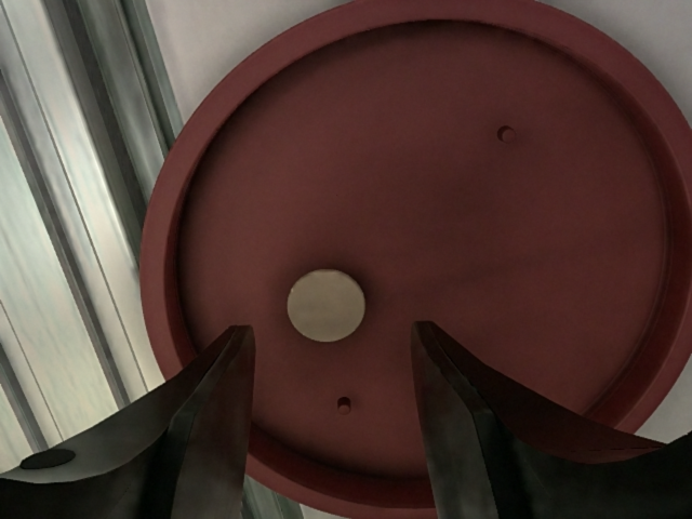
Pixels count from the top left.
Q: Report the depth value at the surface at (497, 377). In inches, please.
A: ~4 inches.
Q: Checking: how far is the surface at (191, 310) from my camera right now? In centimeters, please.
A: ~17 centimeters.
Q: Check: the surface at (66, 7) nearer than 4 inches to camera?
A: Nope.
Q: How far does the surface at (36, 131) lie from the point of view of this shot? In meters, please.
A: ~0.16 meters.
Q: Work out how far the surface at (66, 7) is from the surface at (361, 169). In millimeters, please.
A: ~90 millimeters.
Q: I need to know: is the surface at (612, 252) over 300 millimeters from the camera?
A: Nope.
